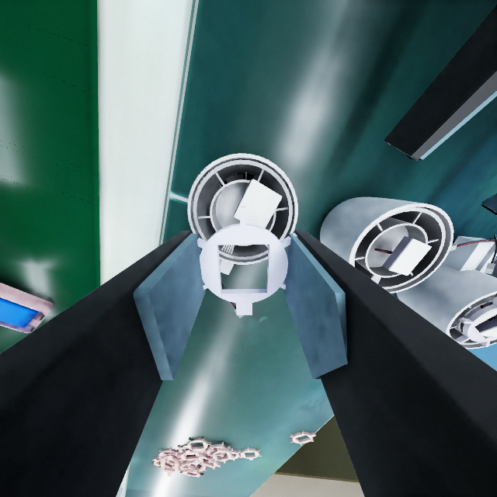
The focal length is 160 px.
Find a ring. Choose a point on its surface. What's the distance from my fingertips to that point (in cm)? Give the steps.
Where the fingertips would meet: at (243, 264), depth ≈ 7.3 cm
Ring: at (209, 263), depth ≈ 6.8 cm
Forward = object depth - fingertip depth = 6.8 - 7.3 = -0.5 cm
Right of the fingertips ≈ -1.4 cm
Down from the fingertips ≈ 0.0 cm
Straight-line distance = √(forward² + right² + down²) = √((-0.5)² + (-1.4)² + 0.0²) = 1.5 cm
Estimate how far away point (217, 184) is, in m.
0.130
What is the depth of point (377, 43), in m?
0.103
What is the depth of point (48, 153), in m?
0.131
